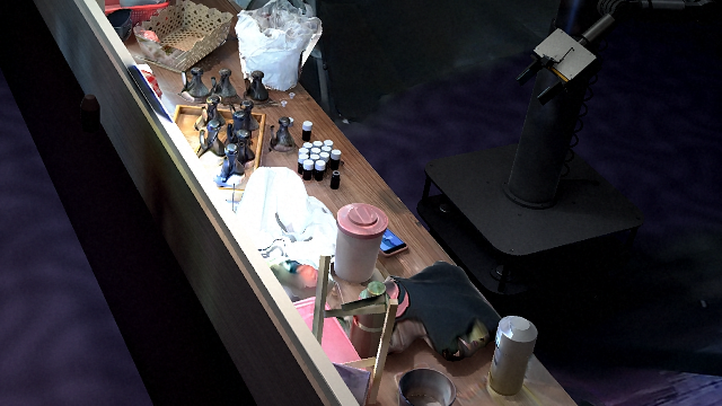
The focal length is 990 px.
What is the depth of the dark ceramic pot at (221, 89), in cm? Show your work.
Real size: about 9.6 cm
Opposite edges: (223, 67), (223, 101)
Size in pixels = 101 - 67 = 34 px
Depth = focal length * real size / size in pixels = 990 * 9.6 / 34 = 279.5 cm
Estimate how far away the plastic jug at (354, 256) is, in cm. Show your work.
Real size: about 9.6 cm
Opposite edges: (335, 254), (376, 260)
Size in pixels = sqrt((376 - 335)^2 + (260 - 254)^2) = 41 px
Depth = focal length * real size / size in pixels = 990 * 9.6 / 41 = 231.8 cm
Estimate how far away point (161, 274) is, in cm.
253.0
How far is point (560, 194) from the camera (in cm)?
329.5
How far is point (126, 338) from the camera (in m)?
3.039
